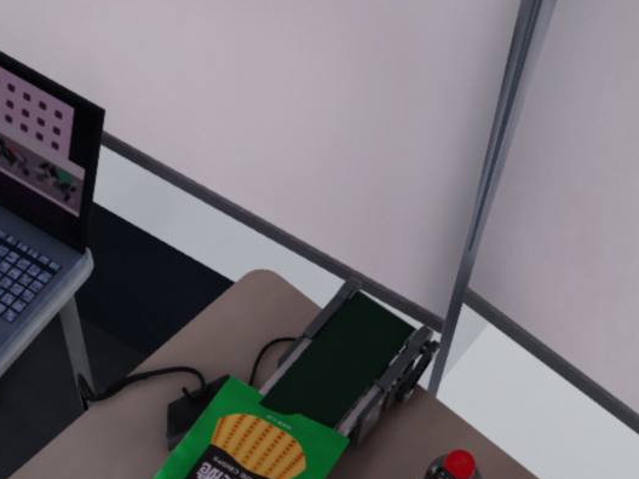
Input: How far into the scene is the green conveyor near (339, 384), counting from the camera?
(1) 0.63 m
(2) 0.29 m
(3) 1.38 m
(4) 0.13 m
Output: 3
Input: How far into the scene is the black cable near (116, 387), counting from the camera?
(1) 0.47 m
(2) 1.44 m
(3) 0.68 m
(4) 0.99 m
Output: 2
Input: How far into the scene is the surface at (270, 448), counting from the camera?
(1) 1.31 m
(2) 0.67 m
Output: 1
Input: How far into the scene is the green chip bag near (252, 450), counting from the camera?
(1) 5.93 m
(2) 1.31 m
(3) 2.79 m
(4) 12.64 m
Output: 2
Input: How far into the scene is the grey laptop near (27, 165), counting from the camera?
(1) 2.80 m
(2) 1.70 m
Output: 2
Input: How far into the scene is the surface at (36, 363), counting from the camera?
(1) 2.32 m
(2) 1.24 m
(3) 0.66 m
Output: 1
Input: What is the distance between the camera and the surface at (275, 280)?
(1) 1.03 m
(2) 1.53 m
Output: 2
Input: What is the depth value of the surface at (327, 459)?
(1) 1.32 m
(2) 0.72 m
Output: 1
